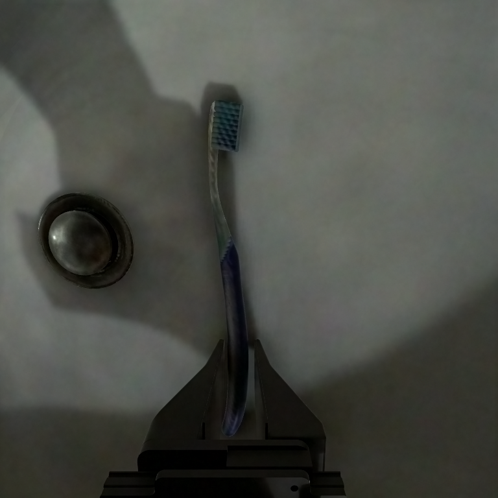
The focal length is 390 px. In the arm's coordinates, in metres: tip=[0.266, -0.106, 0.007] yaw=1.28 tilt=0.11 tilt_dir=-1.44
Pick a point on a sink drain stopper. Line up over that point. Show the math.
Sink drain stopper: at (69, 246)
Where the gripper would land: (240, 343)
Error right in the image: about -0.098 m
Error up in the image: about 0.055 m
Image right, in the arm's axes = (cos(yaw), sin(yaw)) = (cos(1.28), sin(1.28)) = (0.287, 0.958)
Image up, in the arm's axes = (-sin(yaw), cos(yaw)) = (-0.958, 0.287)
Move = error right * image right + error up * image up = -0.098 * (0.287, 0.958) + 0.055 * (-0.958, 0.287) = (-0.081, -0.078) m
New position = tip + move = (0.266, -0.106) + (-0.081, -0.078) = (0.185, -0.184) m
Length of the move = sqrt((-0.081)^2 + (-0.078)^2) = 0.112 m
Lined up to begin with (within 0.02 m)? 0.112 >= 0.02, so no
